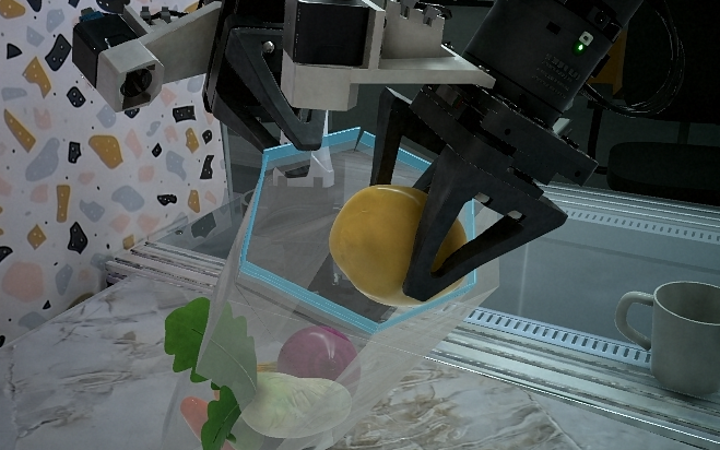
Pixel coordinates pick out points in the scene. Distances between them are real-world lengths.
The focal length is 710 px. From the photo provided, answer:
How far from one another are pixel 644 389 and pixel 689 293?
112 mm

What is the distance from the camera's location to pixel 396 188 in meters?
0.342

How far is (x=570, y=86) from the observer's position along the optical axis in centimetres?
32.7

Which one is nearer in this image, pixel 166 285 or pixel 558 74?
pixel 558 74

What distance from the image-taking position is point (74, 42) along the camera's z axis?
39.7cm

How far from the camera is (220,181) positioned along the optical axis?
1187 millimetres

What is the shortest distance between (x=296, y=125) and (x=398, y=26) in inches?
4.09

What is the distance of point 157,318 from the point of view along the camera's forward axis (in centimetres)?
85.1

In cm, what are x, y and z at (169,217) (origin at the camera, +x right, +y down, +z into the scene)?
(-29.5, -1.1, 109.5)

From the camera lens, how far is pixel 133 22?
40.6 centimetres

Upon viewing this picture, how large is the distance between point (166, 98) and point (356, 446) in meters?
0.634

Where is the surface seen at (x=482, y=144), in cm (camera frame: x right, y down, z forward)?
(5.1, -3.3, 29.6)

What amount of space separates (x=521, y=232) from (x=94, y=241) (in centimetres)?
78.0

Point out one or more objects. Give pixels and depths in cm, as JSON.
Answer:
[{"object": "long white vegetable", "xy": [184, 346], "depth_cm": 44.2}, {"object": "grey mug", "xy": [684, 323], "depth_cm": 67.2}]

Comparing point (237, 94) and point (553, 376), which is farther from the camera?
point (553, 376)

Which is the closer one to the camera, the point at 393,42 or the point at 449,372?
the point at 393,42

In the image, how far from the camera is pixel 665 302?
73.9cm

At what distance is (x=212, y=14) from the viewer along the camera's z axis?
0.423 m
